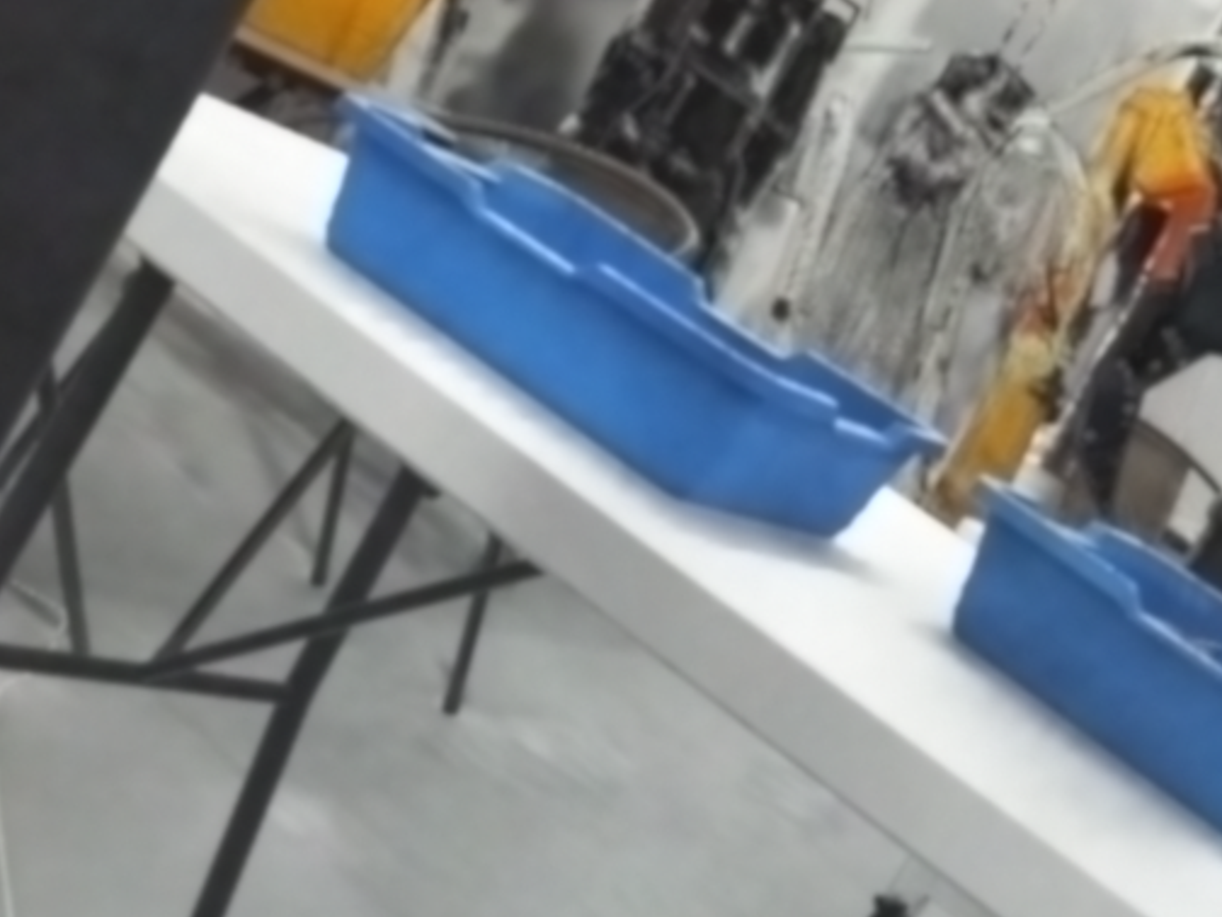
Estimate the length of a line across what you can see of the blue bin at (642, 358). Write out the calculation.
True span ≈ 32.9 cm
Edge pixels: (344, 164), (867, 506)
Span in the image = √((867 − 344)² + (506 − 164)²) = 625 px
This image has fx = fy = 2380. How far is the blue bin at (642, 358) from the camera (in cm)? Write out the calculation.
Depth = focal length × true span ÷ span in the image = 2380 × 32.9 ÷ 625 = 125.3 cm
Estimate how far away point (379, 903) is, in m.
2.601
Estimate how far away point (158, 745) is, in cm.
267.1
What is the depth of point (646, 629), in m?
1.023
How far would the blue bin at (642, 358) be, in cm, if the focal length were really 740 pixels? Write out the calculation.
Depth = focal length × true span ÷ span in the image = 740 × 32.9 ÷ 625 = 39.0 cm
